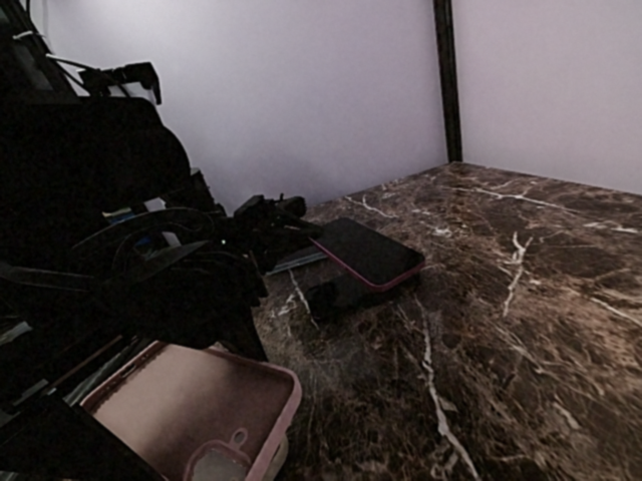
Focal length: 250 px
Camera-to-black phone at pixel x=360, y=251 range? (Unit: millimeters)
Answer: 277 mm or so.
In this picture, how far from the camera is the spot at x=424, y=444? (Unit: millimeters)
Answer: The camera is 165 mm from the spot at x=424, y=444.
Give the depth of the spot at x=468, y=168 relative to the camera. (Unit: millimeters)
Answer: The depth is 646 mm.
